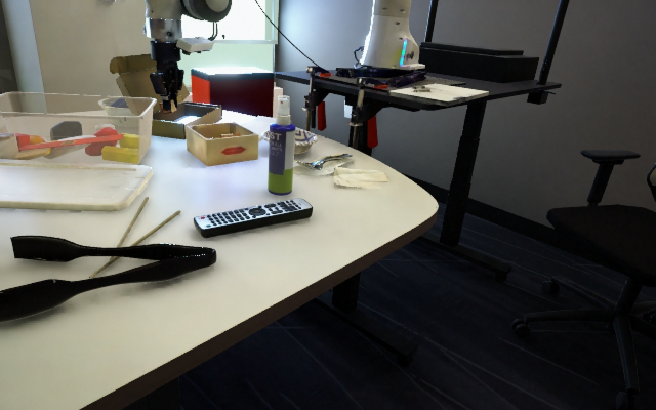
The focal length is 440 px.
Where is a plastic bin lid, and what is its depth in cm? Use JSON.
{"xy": [101, 194], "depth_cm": 79.7}
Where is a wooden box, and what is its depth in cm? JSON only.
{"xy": [218, 149], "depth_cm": 99.5}
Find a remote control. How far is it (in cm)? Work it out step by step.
Pixel: (304, 209)
Endpoints: (195, 228), (312, 207)
Span in the image = sqrt((312 - 195)**2 + (228 - 207)**2) = 119 px
Actual span ~ 20.6 cm
Depth = focal length * actual span / span in the image = 440 * 20.6 / 119 = 76.2 cm
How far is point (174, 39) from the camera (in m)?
1.121
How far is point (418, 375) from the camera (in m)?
1.474
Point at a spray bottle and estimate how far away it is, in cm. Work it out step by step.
Pixel: (281, 174)
Endpoints: (279, 195), (283, 115)
Span in the image = sqrt((283 - 279)**2 + (195 - 115)**2) = 80 px
Actual span ~ 15.8 cm
Depth = focal length * actual span / span in the image = 440 * 15.8 / 80 = 86.9 cm
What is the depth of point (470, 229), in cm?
254.5
